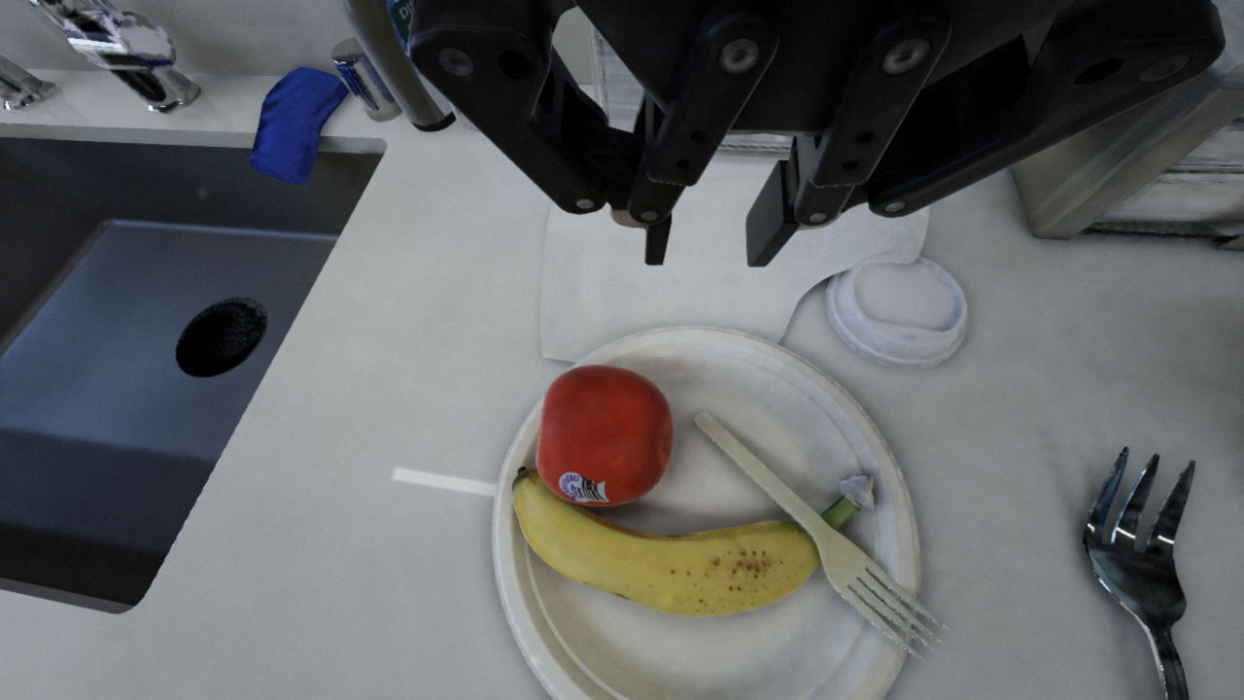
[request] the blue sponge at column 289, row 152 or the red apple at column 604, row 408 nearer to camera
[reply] red apple
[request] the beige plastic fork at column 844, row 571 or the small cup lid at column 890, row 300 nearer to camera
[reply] beige plastic fork
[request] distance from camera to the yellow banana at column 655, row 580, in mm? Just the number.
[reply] 204
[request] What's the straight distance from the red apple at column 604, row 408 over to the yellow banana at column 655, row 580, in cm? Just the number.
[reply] 8.8
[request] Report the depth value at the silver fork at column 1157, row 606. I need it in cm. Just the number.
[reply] 20.8
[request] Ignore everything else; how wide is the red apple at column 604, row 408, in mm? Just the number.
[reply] 68
